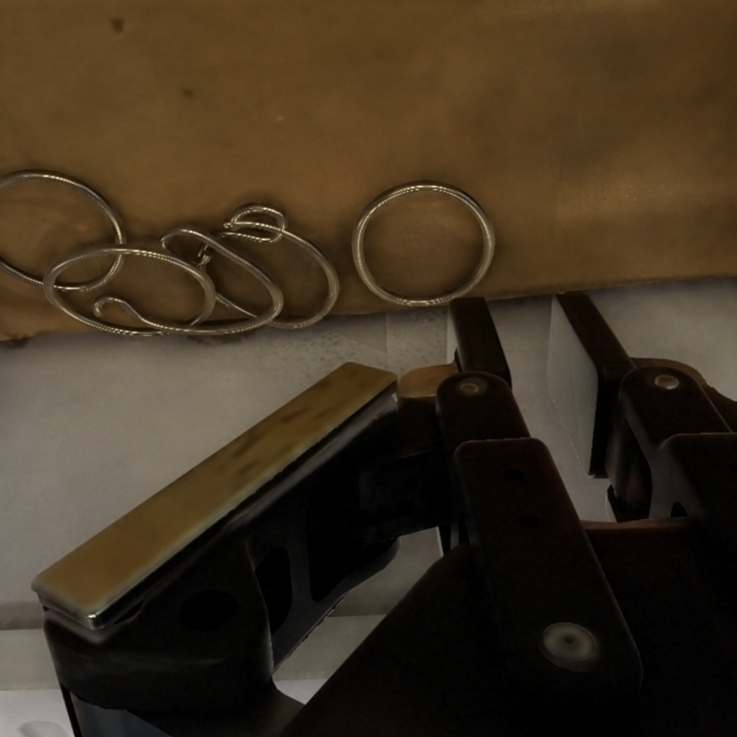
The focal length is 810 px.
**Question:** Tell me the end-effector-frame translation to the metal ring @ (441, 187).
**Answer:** Looks like 1.5 centimeters left, 2.5 centimeters up and 2.4 centimeters forward.

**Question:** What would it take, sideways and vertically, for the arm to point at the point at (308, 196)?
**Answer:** Jog 4.5 centimeters left and 2.1 centimeters up.

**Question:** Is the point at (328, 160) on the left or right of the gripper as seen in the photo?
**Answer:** I'm going with left.

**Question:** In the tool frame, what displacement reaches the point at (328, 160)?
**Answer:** Measured from the fingertips in the gripper's frame, the point at (328, 160) lies 4.0 centimeters left, 3.0 centimeters up and 2.5 centimeters forward.

